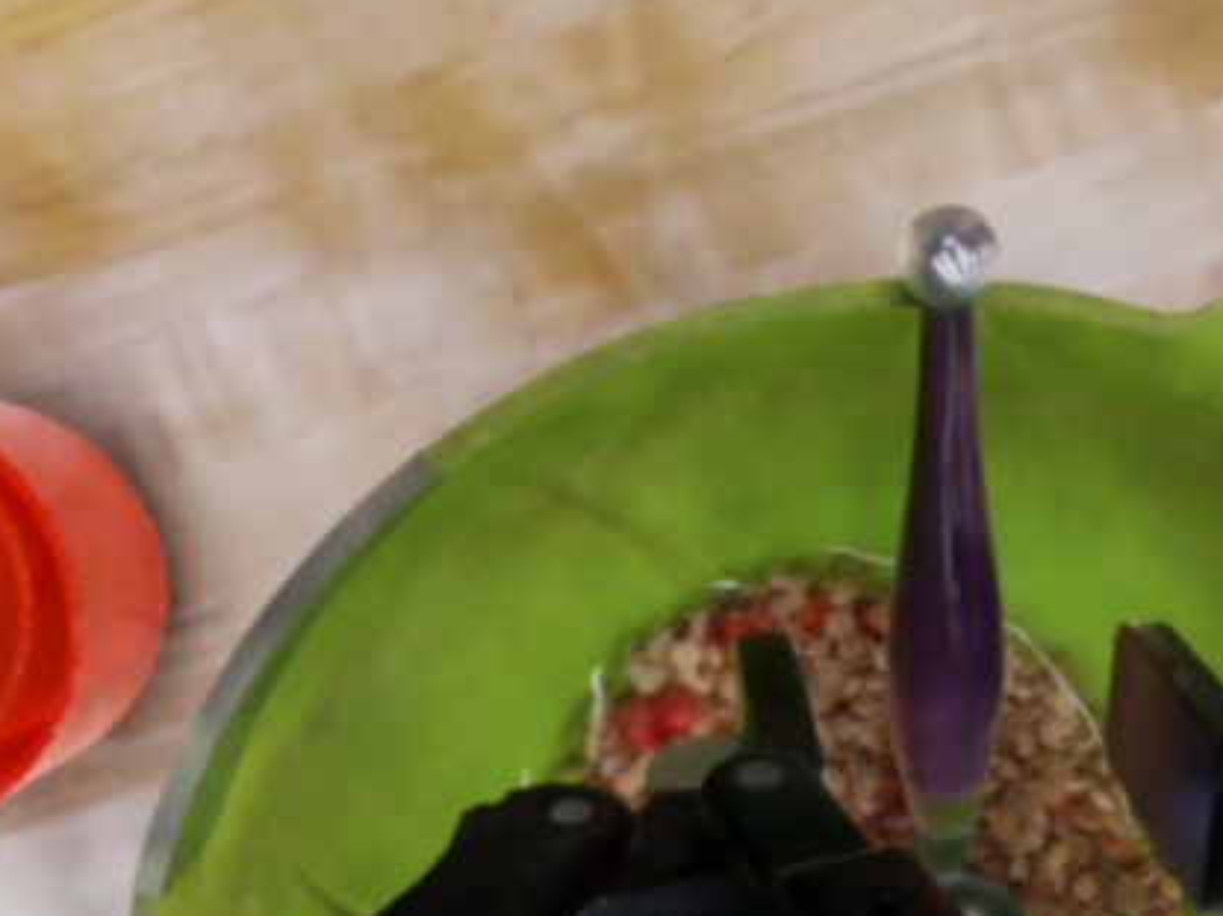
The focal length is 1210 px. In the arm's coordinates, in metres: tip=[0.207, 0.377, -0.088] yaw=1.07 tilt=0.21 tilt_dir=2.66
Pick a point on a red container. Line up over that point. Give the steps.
Red container: pixel (51, 484)
Where the gripper would land: (934, 675)
Gap right in the image: about -0.139 m
Gap up in the image: about 0.029 m
Image right, in the arm's axes = (cos(yaw), sin(yaw)) = (cos(1.07), sin(1.07)) = (0.480, 0.877)
Image up, in the arm's axes = (-sin(yaw), cos(yaw)) = (-0.877, 0.480)
Move = gap right * image right + gap up * image up = -0.139 * (0.480, 0.877) + 0.029 * (-0.877, 0.480) = (-0.092, -0.108) m
New position = tip + move = (0.207, 0.377) + (-0.092, -0.108) = (0.115, 0.269) m
Distance to move = sqrt((-0.092)^2 + (-0.108)^2) = 0.142 m
Lined up before the move (within 0.02 m)? 0.142 >= 0.02, so no
